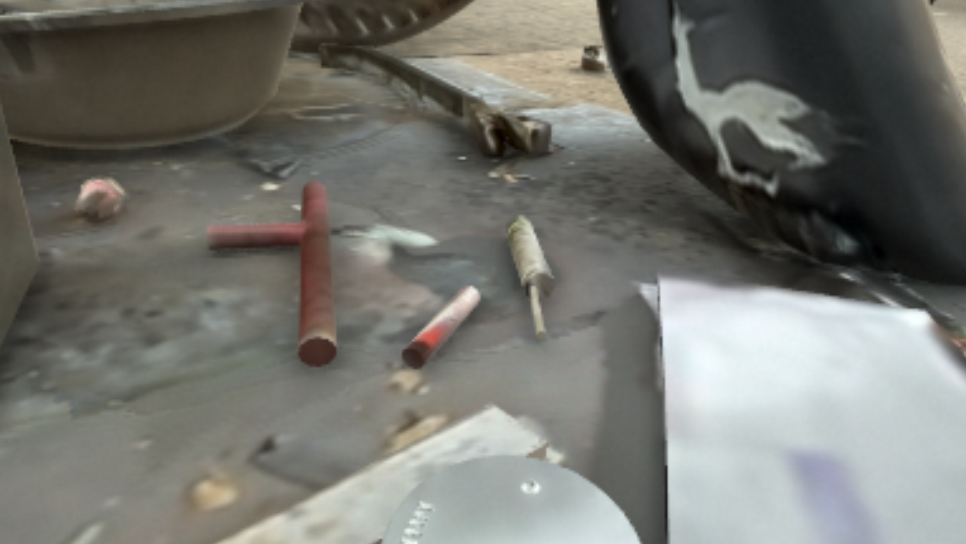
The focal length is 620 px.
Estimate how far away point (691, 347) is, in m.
0.27
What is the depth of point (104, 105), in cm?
35.7
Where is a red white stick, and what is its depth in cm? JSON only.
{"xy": [469, 299], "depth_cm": 27.4}
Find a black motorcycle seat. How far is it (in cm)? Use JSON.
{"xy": [840, 54], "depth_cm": 32.3}
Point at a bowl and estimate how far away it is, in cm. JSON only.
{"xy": [213, 41], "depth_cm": 36.9}
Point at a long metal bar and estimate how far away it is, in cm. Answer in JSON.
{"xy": [489, 122], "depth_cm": 45.9}
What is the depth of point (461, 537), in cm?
12.5
